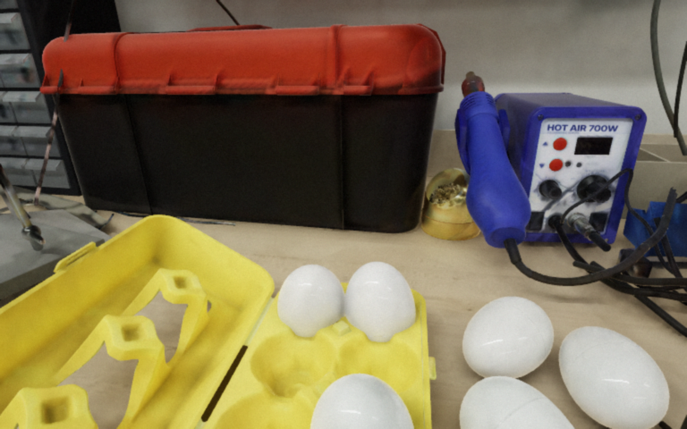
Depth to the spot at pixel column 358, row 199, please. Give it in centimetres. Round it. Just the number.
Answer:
43
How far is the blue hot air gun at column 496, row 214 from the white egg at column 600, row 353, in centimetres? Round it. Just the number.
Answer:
14
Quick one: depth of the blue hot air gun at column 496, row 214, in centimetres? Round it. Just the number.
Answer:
32
